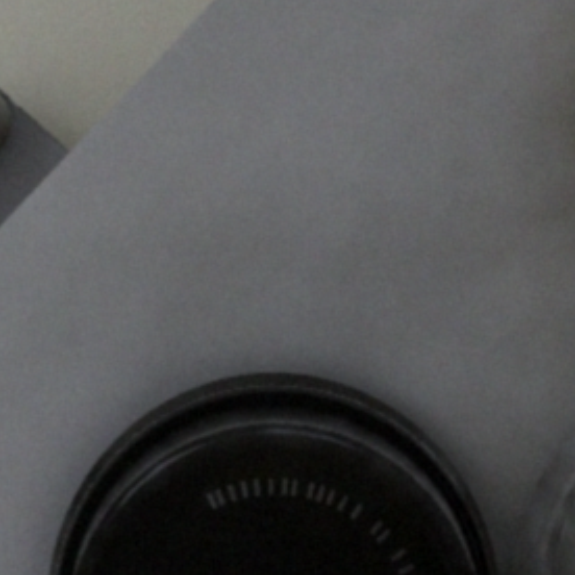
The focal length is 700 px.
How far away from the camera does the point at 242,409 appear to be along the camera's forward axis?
0.421 feet

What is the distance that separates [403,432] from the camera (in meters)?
0.129

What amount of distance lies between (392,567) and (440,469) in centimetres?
2.1

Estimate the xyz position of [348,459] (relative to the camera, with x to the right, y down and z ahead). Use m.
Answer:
(0.010, 0.029, 0.116)

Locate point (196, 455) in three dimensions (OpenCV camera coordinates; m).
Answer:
(-0.015, 0.028, 0.116)

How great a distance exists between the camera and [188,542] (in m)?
0.115

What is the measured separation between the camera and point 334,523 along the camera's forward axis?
11.6 cm

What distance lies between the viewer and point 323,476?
0.383ft

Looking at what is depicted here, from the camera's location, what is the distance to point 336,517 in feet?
0.381

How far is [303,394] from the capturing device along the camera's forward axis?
0.423ft

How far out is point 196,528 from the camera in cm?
11.5

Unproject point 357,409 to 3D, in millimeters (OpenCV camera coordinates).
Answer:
(13, 23, 129)

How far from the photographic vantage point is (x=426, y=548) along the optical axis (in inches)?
4.57
